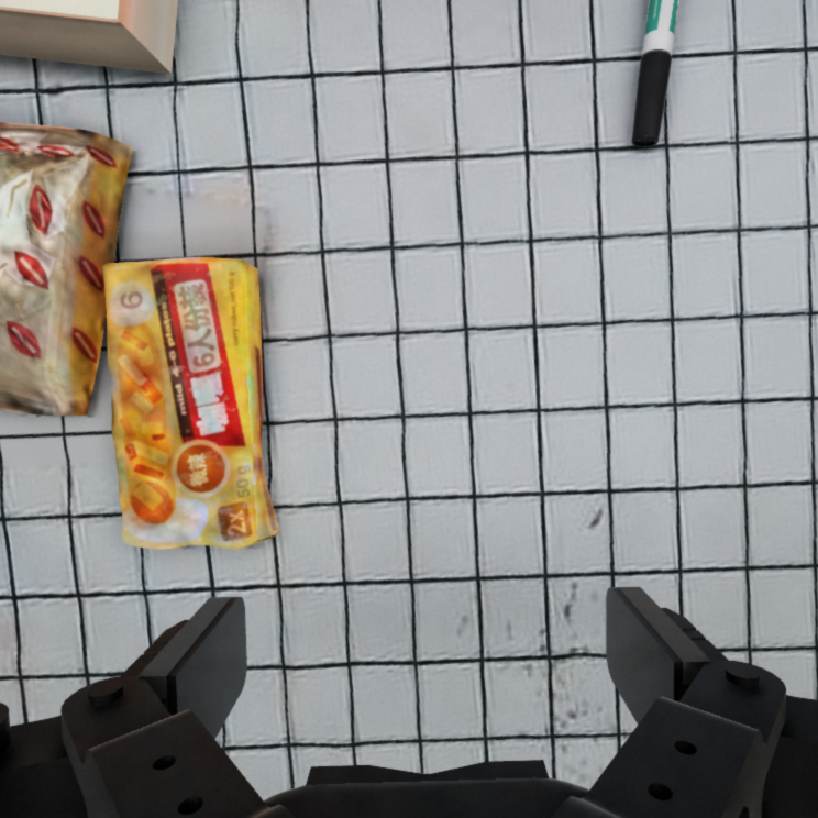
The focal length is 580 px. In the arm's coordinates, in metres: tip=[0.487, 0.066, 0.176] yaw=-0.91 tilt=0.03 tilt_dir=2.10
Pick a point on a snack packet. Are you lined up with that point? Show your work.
Snack packet: pixel (15, 272)
Going straight down, the gripper lands at: (434, 476)
Offset right in the image ≈ -0.213 m
Offset up in the image ≈ 0.114 m
Image right, in the arm's axes = (cos(yaw), sin(yaw)) = (cos(-0.91), sin(-0.91)) = (0.614, -0.790)
Image up, in the arm's axes = (-sin(yaw), cos(yaw)) = (0.790, 0.614)
Move = offset right × image right + offset up × image up = -0.213 × (0.614, -0.790) + 0.114 × (0.790, 0.614) = (-0.041, 0.238) m
Target = tip + move = (0.487, 0.066) + (-0.041, 0.238) = (0.446, 0.304) m
Distance to move = √((-0.041)² + 0.238²) = 0.242 m
Lined up (within 0.02 m)? 0.242 ≥ 0.02, so no
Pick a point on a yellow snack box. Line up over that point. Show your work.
Yellow snack box: pixel (165, 383)
Going straight down, the gripper lands at: (434, 476)
Offset right in the image ≈ -0.140 m
Offset up in the image ≈ 0.056 m
Image right, in the arm's axes = (cos(yaw), sin(yaw)) = (cos(-0.91), sin(-0.91)) = (0.614, -0.790)
Image up, in the arm's axes = (-sin(yaw), cos(yaw)) = (0.790, 0.614)
Move = offset right × image right + offset up × image up = -0.140 × (0.614, -0.790) + 0.056 × (0.790, 0.614) = (-0.042, 0.145) m
Target = tip + move = (0.487, 0.066) + (-0.042, 0.145) = (0.445, 0.211) m
Distance to move = √((-0.042)² + 0.145²) = 0.151 m
Lined up already (within 0.02 m)? 0.151 ≥ 0.02, so no
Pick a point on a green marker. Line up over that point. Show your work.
Green marker: pixel (660, 6)
Going straight down, the gripper lands at: (434, 476)
Offset right in the image ≈ 0.120 m
Offset up in the image ≈ 0.246 m
Image right, in the arm's axes = (cos(yaw), sin(yaw)) = (cos(-0.91), sin(-0.91)) = (0.614, -0.790)
Image up, in the arm's axes = (-sin(yaw), cos(yaw)) = (0.790, 0.614)
Move = offset right × image right + offset up × image up = 0.120 × (0.614, -0.790) + 0.246 × (0.790, 0.614) = (0.268, 0.056) m
Target = tip + move = (0.487, 0.066) + (0.268, 0.056) = (0.755, 0.122) m
Distance to move = √(0.268² + 0.056²) = 0.274 m
Lined up already (within 0.02 m)? 0.274 ≥ 0.02, so no
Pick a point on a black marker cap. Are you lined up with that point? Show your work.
Black marker cap: pixel (655, 95)
Going straight down, the gripper lands at: (434, 476)
Offset right in the image ≈ 0.118 m
Offset up in the image ≈ 0.201 m
Image right, in the arm's axes = (cos(yaw), sin(yaw)) = (cos(-0.91), sin(-0.91)) = (0.614, -0.790)
Image up, in the arm's axes = (-sin(yaw), cos(yaw)) = (0.790, 0.614)
Move = offset right × image right + offset up × image up = 0.118 × (0.614, -0.790) + 0.201 × (0.790, 0.614) = (0.231, 0.030) m
Target = tip + move = (0.487, 0.066) + (0.231, 0.030) = (0.718, 0.096) m
Distance to move = √(0.231² + 0.030²) = 0.233 m
Lined up (within 0.02 m)? 0.233 ≥ 0.02, so no
